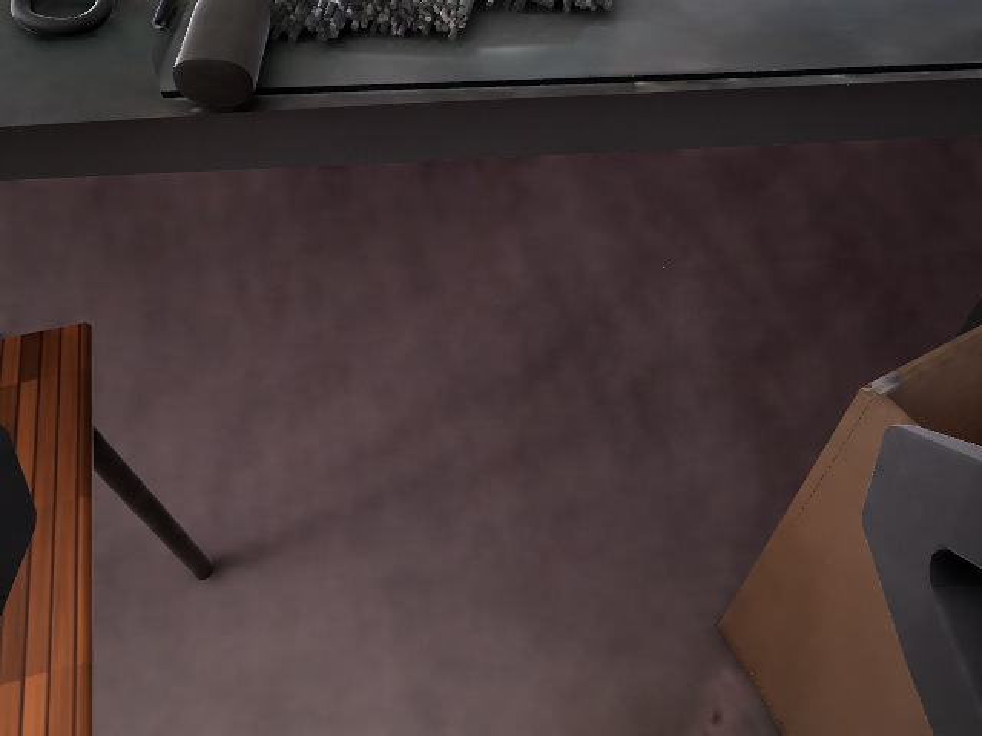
Input: Still short of the white mallet after the jaws advance 50 centimetres straight ahead? Reply YES or NO.
Output: NO
Input: Still short of point (367,114) after the jaws advance 80 centimetres straight ahead? Reply YES or NO.
Output: NO
Input: Still short of point (318,26) after the jaws advance 60 centimetres straight ahead? Reply YES or NO.
Output: NO
